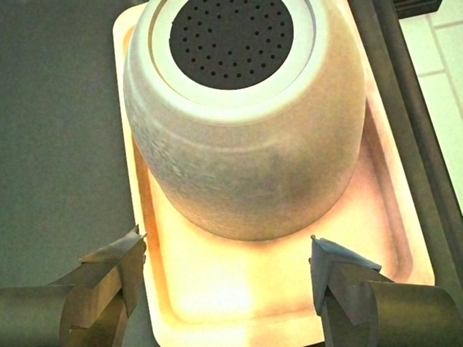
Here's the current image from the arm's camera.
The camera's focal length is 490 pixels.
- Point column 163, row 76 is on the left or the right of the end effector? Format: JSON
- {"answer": "left"}
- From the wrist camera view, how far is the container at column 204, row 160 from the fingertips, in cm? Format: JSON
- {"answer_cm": 3.6}
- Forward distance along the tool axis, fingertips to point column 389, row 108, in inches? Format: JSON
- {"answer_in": 4.4}
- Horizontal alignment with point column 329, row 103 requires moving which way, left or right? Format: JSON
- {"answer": "right"}
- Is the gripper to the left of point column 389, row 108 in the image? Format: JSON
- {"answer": true}
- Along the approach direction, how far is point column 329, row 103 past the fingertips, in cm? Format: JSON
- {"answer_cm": 0.9}
